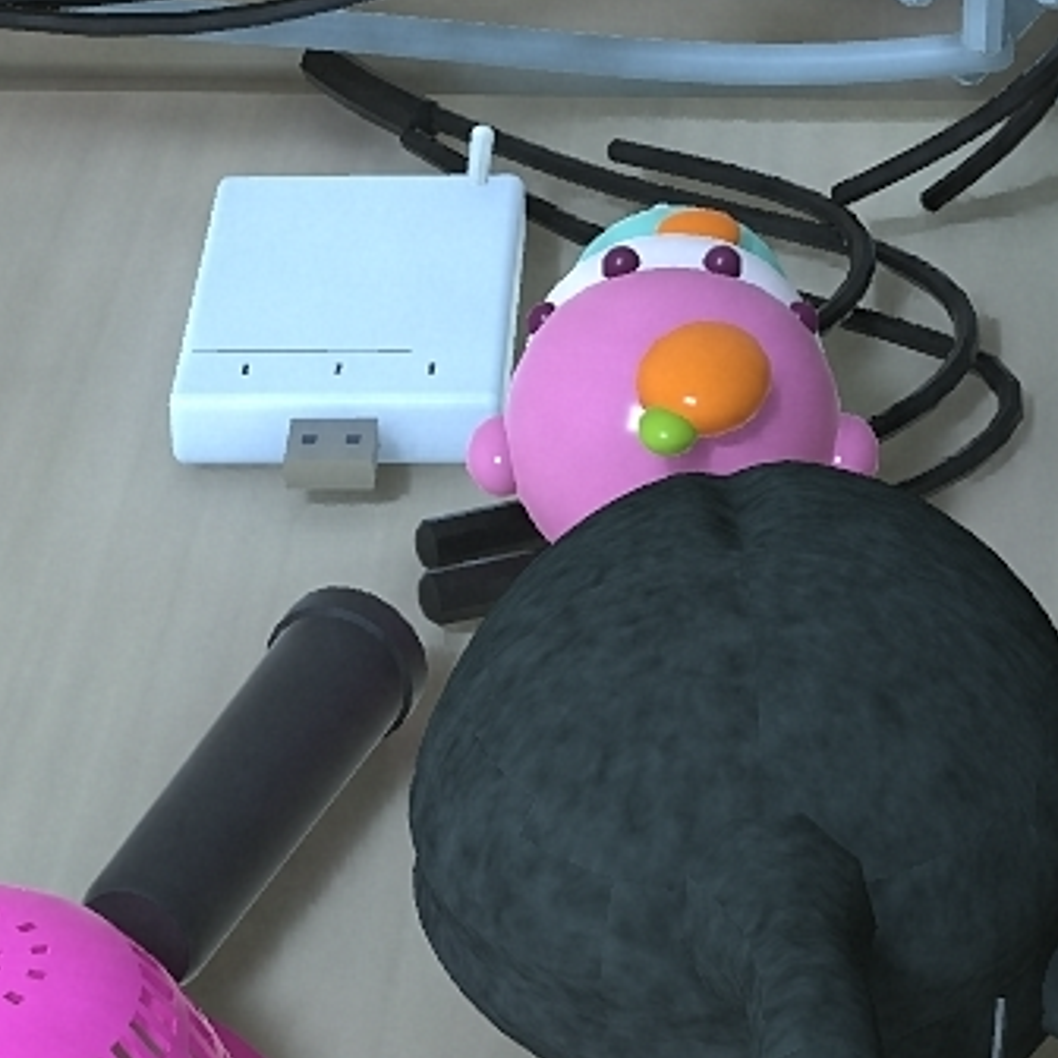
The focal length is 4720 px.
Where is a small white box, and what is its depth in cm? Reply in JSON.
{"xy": [388, 360], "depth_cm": 65.6}
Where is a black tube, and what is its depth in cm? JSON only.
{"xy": [193, 839], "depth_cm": 54.5}
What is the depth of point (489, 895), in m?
0.490
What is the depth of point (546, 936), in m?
0.485
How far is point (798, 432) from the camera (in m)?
0.599
